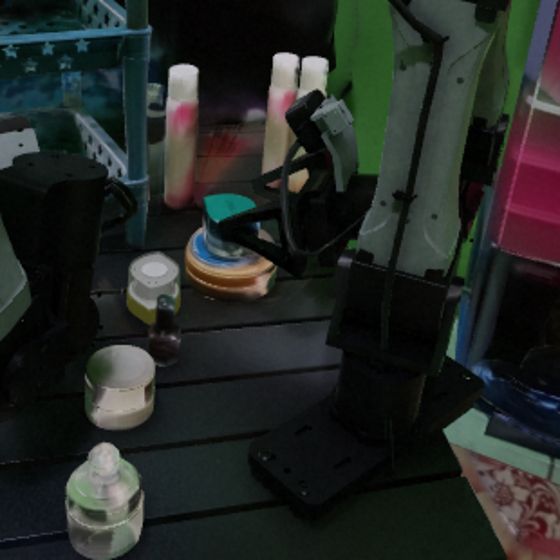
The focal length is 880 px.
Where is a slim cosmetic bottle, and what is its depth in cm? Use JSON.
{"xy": [185, 121], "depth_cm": 87.7}
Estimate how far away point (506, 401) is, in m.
1.410
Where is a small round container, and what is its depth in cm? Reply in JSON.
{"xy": [103, 521], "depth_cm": 52.6}
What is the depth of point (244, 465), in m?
0.627
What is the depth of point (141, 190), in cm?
80.5
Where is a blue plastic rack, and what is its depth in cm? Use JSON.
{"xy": [132, 51], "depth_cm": 73.8}
